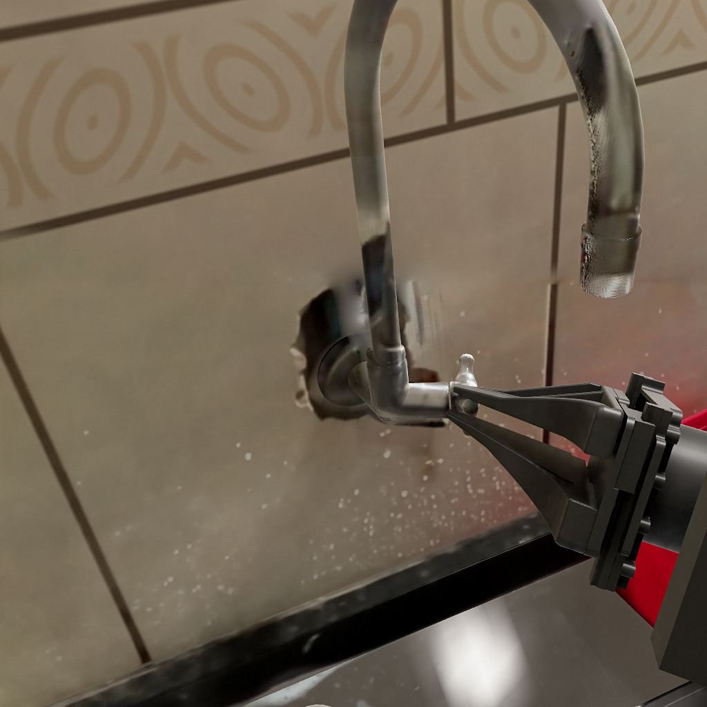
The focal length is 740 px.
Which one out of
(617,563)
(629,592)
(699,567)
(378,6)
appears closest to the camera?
(699,567)

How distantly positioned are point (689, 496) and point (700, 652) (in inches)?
3.09

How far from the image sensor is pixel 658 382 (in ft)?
1.22

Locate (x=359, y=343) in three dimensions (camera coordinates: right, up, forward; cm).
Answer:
(0.4, 0.6, 45.1)

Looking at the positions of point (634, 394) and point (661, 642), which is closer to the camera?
point (661, 642)

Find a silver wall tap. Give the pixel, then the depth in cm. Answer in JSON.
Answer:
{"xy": [381, 382], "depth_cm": 41.1}

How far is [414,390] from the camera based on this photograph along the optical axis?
0.42 m

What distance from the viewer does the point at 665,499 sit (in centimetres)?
31.5

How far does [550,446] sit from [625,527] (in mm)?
97

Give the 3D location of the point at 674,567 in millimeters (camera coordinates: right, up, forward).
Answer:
(119, -79, 273)

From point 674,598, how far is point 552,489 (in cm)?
7.7

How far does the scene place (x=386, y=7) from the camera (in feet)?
0.94

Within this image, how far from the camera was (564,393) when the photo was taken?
1.300 feet

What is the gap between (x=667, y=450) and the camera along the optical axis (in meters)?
0.31

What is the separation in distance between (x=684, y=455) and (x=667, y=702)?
32.8 cm

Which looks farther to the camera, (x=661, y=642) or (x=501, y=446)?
(x=501, y=446)

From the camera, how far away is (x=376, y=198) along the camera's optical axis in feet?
1.14

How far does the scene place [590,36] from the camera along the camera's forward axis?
8.20 inches
